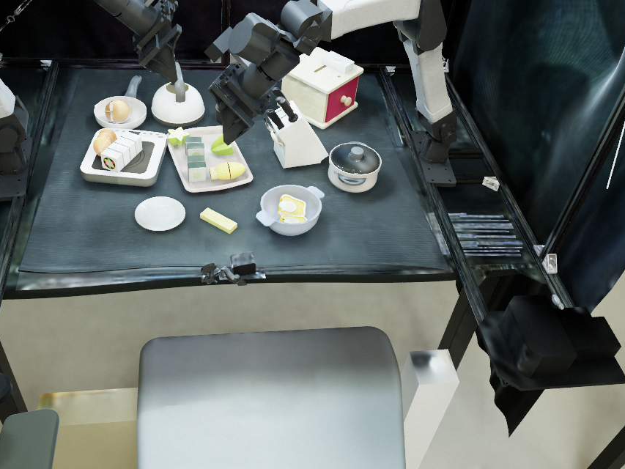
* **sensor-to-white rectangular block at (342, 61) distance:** 5.1 ft
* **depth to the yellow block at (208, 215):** 4.2 ft
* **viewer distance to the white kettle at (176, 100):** 4.8 ft
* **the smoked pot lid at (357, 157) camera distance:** 4.5 ft
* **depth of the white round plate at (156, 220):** 4.2 ft
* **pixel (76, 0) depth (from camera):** 5.1 ft
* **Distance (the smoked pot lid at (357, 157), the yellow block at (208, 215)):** 1.1 ft
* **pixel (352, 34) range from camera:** 5.6 ft
